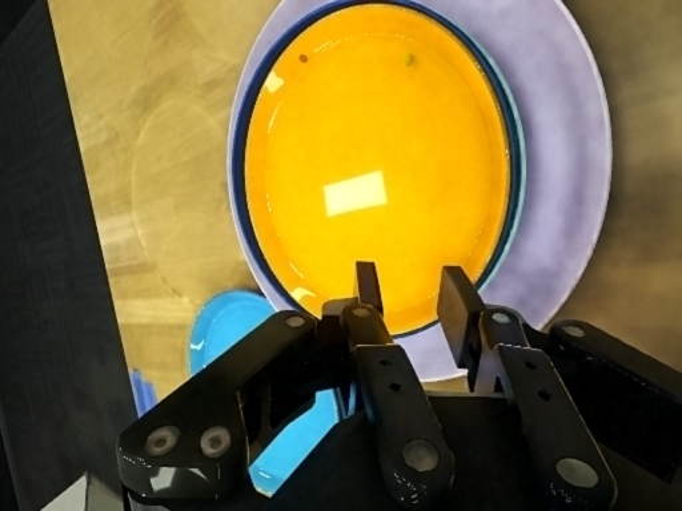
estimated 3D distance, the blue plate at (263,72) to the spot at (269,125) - 0.033 m.
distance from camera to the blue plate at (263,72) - 0.269 m.
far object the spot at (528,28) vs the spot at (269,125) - The spot at (269,125).
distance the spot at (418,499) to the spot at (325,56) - 0.239 m.
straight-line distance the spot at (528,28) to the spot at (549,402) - 0.186 m.
